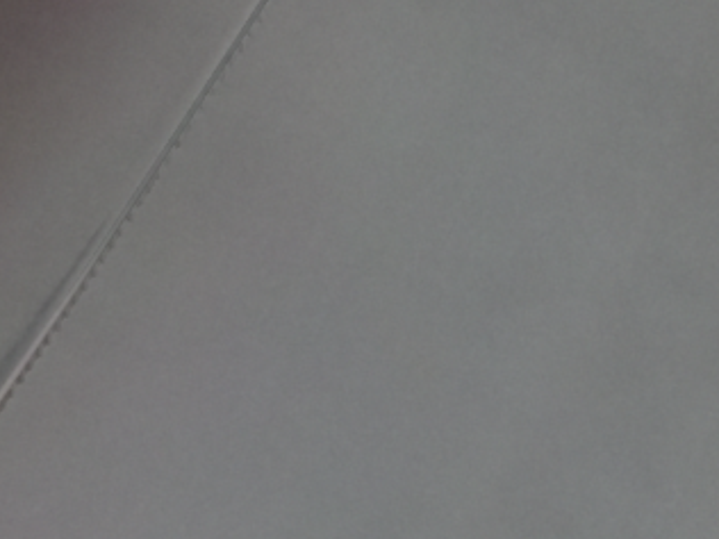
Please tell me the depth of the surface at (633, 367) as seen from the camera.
12.8 ft.
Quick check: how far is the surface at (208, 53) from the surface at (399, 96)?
1.1 ft.
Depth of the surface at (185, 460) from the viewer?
11.8 ft.
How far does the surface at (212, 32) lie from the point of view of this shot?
12.6 ft.
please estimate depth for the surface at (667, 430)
12.7 ft.
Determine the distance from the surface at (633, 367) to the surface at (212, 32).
3.0 ft.
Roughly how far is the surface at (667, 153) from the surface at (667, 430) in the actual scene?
1.7 ft.
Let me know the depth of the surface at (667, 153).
13.3 ft.
